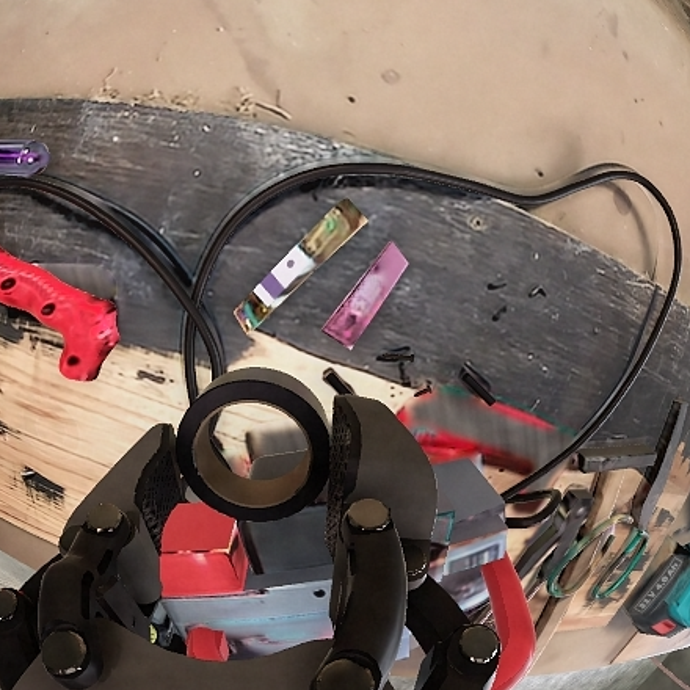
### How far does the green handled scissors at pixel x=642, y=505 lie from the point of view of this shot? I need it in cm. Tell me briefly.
Roughly 29 cm.

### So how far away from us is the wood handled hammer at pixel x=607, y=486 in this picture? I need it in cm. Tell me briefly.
Roughly 27 cm from the viewpoint.

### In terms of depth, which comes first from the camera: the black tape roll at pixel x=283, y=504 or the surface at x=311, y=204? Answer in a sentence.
Pretty sure it's the black tape roll at pixel x=283, y=504.

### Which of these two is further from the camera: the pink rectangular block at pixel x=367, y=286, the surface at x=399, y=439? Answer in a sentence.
The pink rectangular block at pixel x=367, y=286 is more distant.

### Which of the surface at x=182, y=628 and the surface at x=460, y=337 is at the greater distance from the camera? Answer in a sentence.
I'd go with the surface at x=460, y=337.

